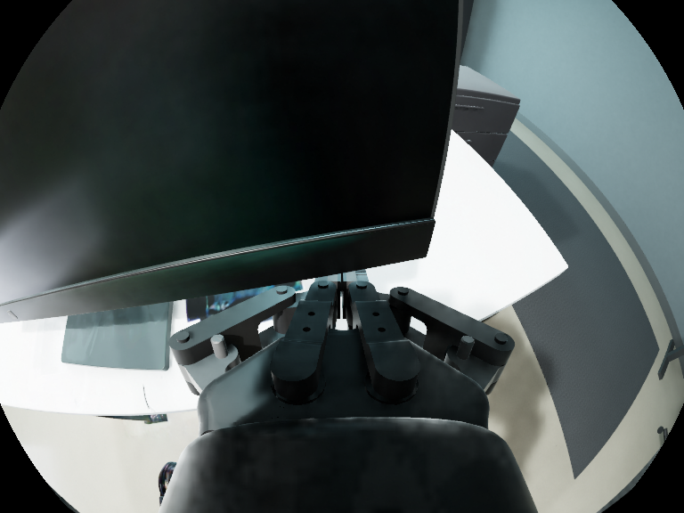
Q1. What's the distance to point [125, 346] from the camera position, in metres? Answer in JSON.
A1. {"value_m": 0.221}

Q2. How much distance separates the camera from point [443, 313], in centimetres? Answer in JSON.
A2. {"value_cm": 9.4}

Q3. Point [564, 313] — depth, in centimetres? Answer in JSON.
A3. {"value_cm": 102.3}

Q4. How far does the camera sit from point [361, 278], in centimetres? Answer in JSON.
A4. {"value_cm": 13.6}

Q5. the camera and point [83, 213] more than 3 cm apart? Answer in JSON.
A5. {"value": true}

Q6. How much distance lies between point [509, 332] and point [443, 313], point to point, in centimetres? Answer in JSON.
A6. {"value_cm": 121.3}

